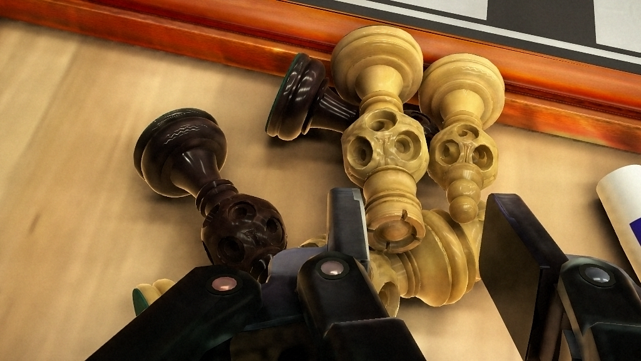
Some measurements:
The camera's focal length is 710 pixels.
forward distance from fingertips along the tool axis to the dark chessman at pixel (304, 78) (millimetres): 58
fingertip closer (the light pawn at pixel (464, 114) or the surface at (49, 200)): light pawn at pixel (464, 114)
the surface at (514, 163) ahead of fingertips along the tool axis (millimetres): 71
the dark chessman at pixel (304, 78) L/R of the fingertips: left
gripper line to the dark chessman at pixel (304, 78), vertical (wrist cam) (millimetres; positive means up): +21
gripper-frame vertical shift to the surface at (203, 161) (millimetres; use signs: + is up): +3
